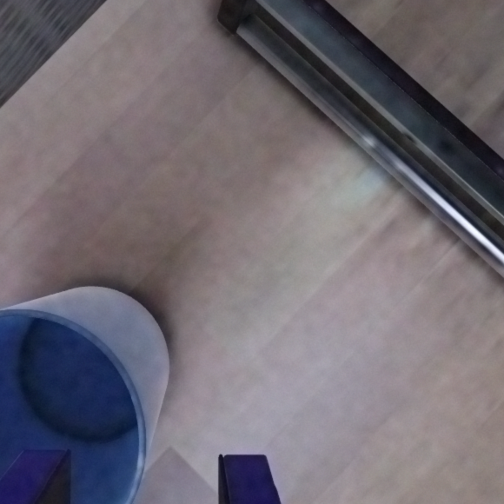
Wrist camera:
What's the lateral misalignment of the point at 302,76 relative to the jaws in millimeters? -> right by 65
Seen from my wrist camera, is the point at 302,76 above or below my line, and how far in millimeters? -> up by 138
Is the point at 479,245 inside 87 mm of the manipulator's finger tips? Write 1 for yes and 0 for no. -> 0
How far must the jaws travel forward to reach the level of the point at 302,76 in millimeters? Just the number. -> 110
